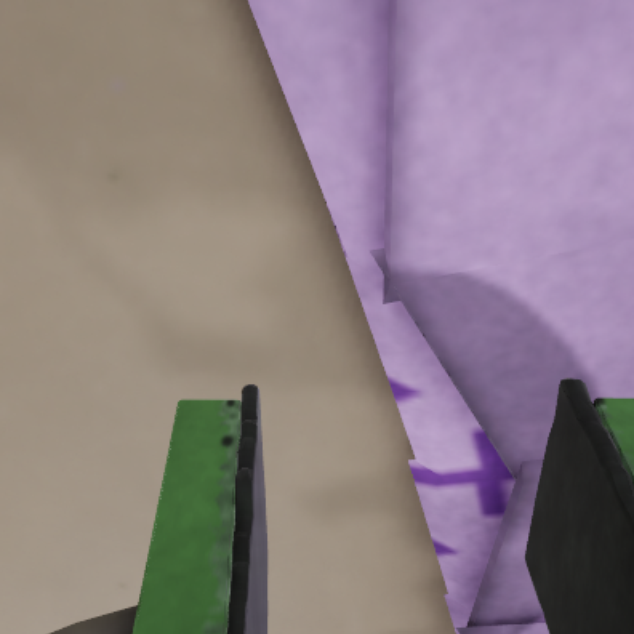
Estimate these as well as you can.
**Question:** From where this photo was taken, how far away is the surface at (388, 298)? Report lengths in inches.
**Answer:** Approximately 6.0 inches.

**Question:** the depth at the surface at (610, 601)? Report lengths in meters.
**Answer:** The surface at (610, 601) sits about 0.065 meters away.

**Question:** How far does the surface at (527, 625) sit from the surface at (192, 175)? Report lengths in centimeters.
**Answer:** Best guess: 16.3 centimeters.

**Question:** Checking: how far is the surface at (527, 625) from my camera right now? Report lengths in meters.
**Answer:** Maybe 0.220 meters.

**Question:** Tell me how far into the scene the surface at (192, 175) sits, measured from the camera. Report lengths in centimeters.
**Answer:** That's 15.1 centimeters.

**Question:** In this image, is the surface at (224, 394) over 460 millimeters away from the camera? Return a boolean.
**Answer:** False

